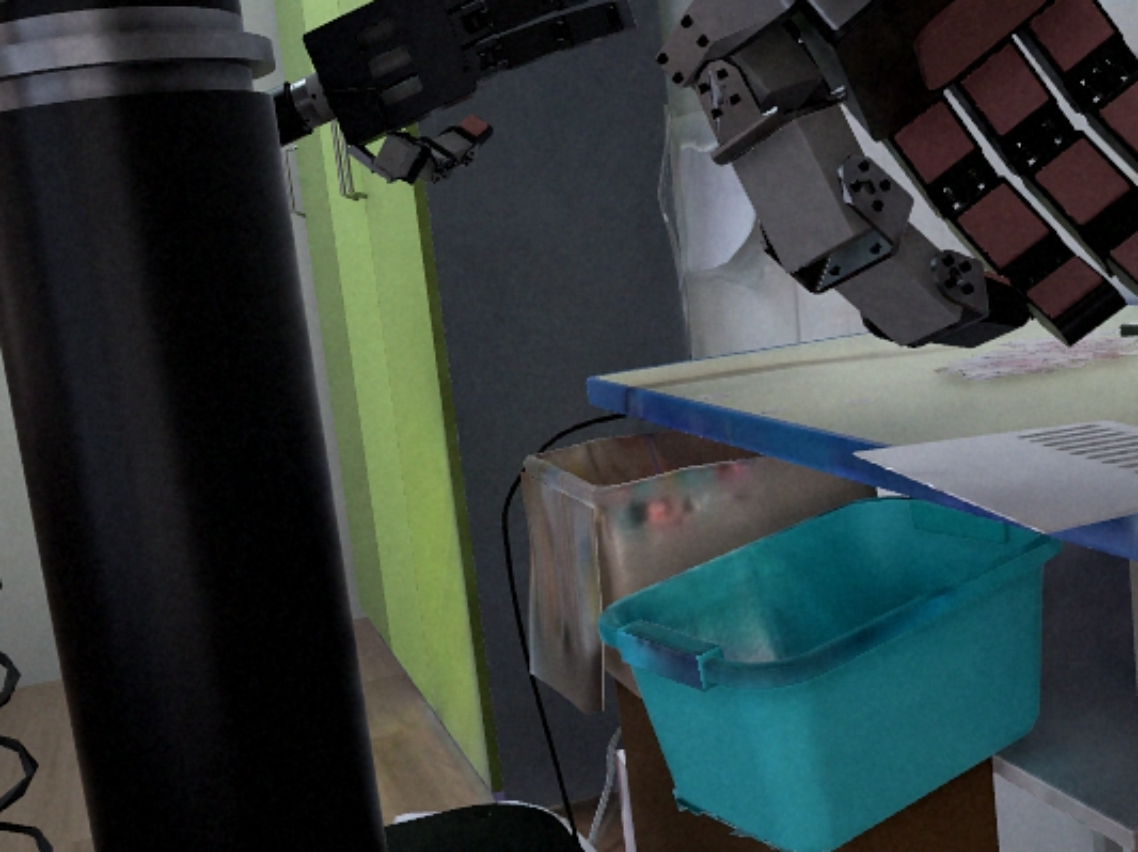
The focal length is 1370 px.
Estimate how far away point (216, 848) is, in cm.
74.1
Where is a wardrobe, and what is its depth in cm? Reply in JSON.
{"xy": [398, 265], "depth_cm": 209.2}
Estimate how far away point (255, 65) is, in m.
0.755
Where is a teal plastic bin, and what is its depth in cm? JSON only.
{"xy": [855, 680], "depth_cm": 61.2}
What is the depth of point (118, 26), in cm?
68.9
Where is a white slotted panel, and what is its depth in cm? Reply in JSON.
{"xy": [1064, 468], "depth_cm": 55.8}
